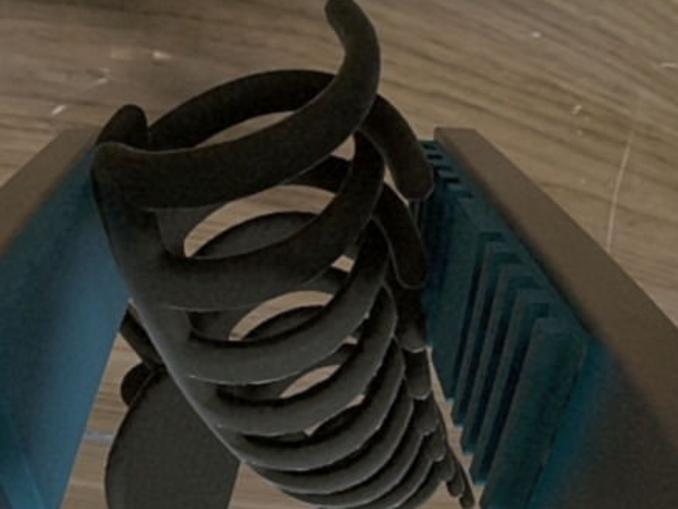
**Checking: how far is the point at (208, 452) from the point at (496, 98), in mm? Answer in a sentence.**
The point at (496, 98) lies at a distance from the point at (208, 452) of about 143mm.

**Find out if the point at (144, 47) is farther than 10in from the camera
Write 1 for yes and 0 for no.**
0

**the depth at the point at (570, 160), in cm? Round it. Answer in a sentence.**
The point at (570, 160) lies at roughly 21cm from the camera.

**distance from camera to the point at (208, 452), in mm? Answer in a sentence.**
The point at (208, 452) lies at roughly 97mm from the camera.

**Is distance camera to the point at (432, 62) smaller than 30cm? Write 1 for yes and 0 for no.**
1

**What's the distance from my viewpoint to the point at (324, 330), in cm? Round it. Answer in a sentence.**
Seen from the camera, the point at (324, 330) lies at a depth of 7cm.

